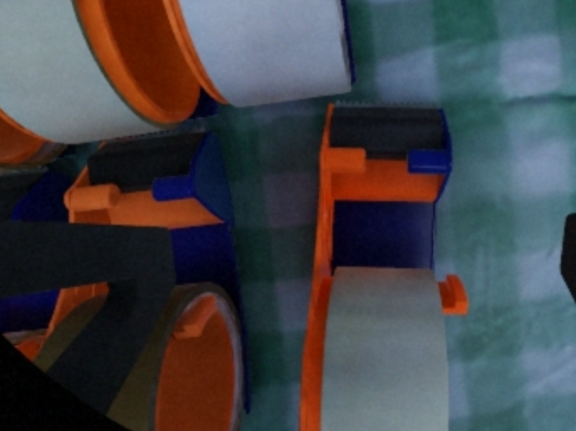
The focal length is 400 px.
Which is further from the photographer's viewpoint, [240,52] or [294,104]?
[294,104]

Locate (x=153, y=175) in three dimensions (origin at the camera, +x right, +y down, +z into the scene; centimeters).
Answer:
(-5.9, -2.0, 20.1)

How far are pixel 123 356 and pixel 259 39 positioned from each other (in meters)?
0.100

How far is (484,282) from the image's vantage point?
203 millimetres

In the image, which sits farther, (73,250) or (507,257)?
(507,257)

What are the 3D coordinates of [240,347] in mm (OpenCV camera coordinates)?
(-21, 68, 227)

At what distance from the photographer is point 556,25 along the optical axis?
0.576 feet

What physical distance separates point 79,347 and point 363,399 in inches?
3.58

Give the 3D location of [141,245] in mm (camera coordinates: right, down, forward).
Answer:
(-27, 5, 88)

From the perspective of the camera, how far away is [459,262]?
0.205 meters

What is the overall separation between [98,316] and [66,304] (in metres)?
0.120

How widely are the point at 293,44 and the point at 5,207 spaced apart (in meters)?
0.162

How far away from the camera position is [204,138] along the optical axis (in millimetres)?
202

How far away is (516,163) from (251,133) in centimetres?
14.1

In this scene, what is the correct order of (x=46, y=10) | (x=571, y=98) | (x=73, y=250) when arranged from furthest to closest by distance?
(x=571, y=98), (x=46, y=10), (x=73, y=250)

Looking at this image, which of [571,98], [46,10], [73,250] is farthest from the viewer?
[571,98]

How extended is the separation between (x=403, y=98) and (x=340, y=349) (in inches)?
5.06

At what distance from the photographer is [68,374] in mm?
77

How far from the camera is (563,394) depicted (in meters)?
0.202

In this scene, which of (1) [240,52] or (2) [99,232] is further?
(1) [240,52]

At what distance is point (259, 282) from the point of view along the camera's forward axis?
0.230m

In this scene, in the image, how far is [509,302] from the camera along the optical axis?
20.1 centimetres

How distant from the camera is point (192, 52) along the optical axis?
143mm
